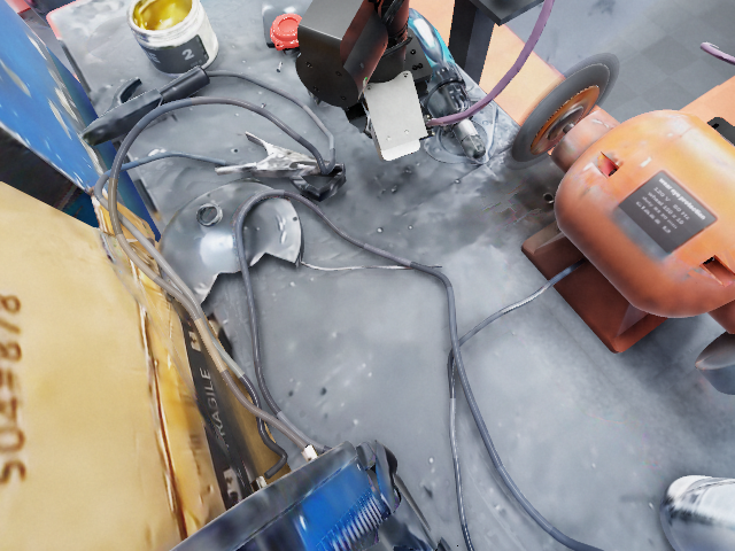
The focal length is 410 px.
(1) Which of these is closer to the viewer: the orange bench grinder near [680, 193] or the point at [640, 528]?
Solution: The orange bench grinder near [680, 193].
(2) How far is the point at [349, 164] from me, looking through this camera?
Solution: About 22.0 inches.
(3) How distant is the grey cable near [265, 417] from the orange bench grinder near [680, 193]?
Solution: About 16.0 inches.
